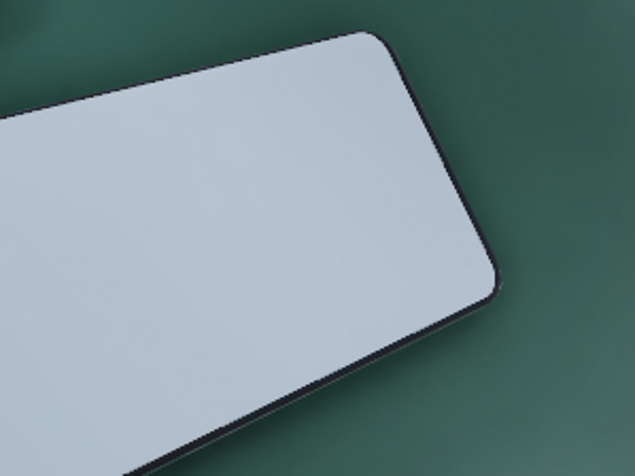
Query: the depth at the spot at pixel (359, 86)? No need to be exact.
Result: 26 centimetres
Query: Distance from the spot at pixel (111, 436) to the spot at pixel (113, 317)? No need to be exact.
Result: 2 centimetres
Query: Compute the norm of the vector from the spot at pixel (334, 45) to the spot at pixel (359, 86). No need to be exact.
Result: 1 centimetre
Query: Is the spot at pixel (153, 245) further back in the scene than the spot at pixel (334, 45)? Yes or no?
Result: no
Query: How far into the scene is the spot at pixel (113, 317), counting from the camera? No need to be exact.
Result: 21 centimetres
Query: What distance is the spot at pixel (175, 88) from the camera at? No need to be exact.
Result: 24 centimetres
Query: For the log: distance between the spot at pixel (153, 245) and the spot at pixel (175, 88)? No need to be exact.
Result: 3 centimetres
Query: What's the distance from my viewpoint to the spot at pixel (111, 436)? No need to be exact.
Result: 20 centimetres
